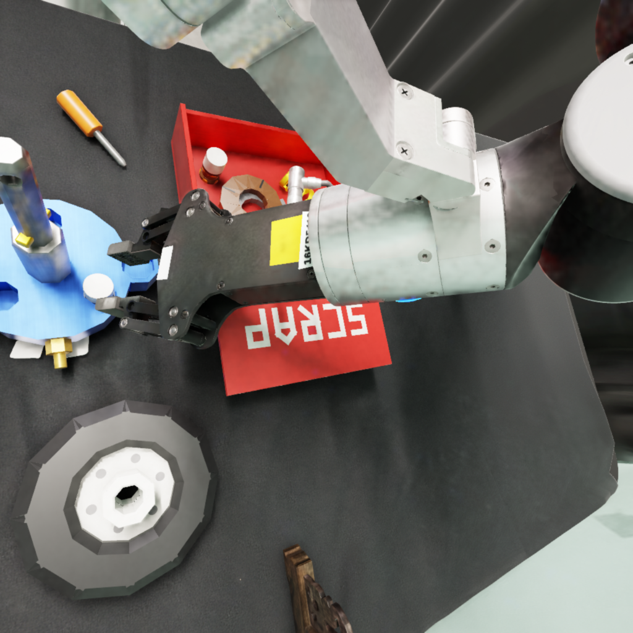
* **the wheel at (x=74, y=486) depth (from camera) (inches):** 8.8
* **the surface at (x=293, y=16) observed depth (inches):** 2.5
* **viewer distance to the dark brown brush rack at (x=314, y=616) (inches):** 10.7
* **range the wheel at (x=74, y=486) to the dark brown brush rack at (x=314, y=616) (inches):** 7.7
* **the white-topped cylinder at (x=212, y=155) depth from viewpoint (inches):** 12.2
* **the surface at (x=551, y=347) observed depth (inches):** 22.2
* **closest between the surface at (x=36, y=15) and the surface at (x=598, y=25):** surface at (x=598, y=25)
